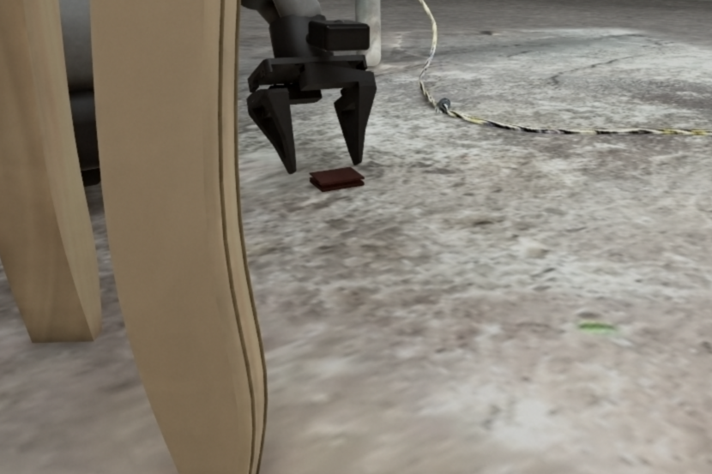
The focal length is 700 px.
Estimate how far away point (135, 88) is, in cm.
23.5
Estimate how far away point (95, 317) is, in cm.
41.0
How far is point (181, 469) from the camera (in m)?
0.274
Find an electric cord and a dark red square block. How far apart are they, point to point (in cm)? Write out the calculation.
Electric cord: pixel (440, 108), depth ≈ 101.3 cm
Dark red square block: pixel (351, 177), depth ≈ 68.3 cm
Offset in the image plane ≈ 12.0 cm
Depth offset = 101.3 − 68.3 = 33.0 cm
Total distance = √(offset in the image plane² + depth offset²) = √(12.0² + 33.0²) = 35.1 cm
